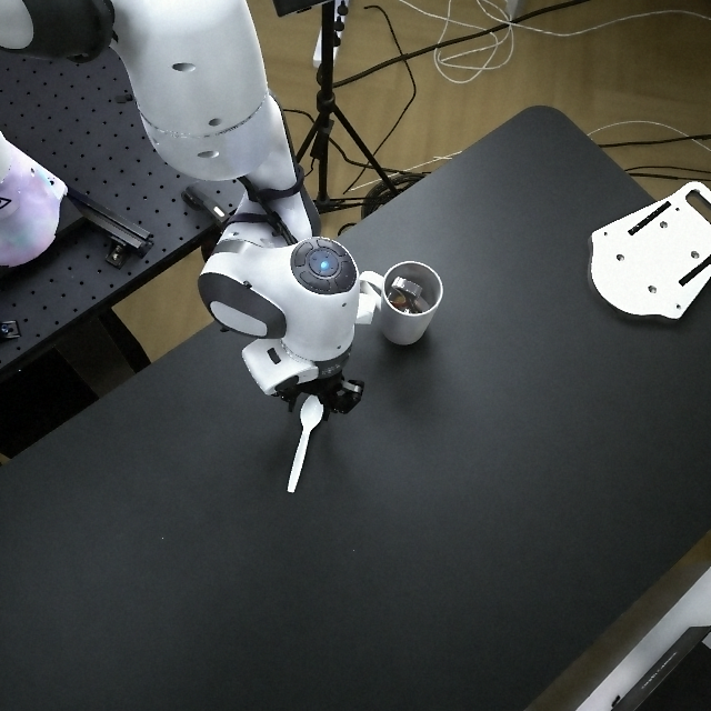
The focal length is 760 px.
Q: How far away does the surface at (326, 486) sit from the point where this was shot? [cm]
A: About 107.3 cm
Q: How much distance separates the camera from the white plastic spoon located at (309, 413)? [cm]
A: About 110.7 cm
Q: Find the real distance, not the image one, between the surface at (334, 466) and the white plastic spoon located at (309, 413). [cm]
A: About 8.6 cm
Q: Determine the distance from the surface at (592, 264) to the surface at (326, 486). [cm]
A: About 54.6 cm
Q: Depth of the surface at (204, 369) from the viewer? [cm]
A: About 112.7 cm
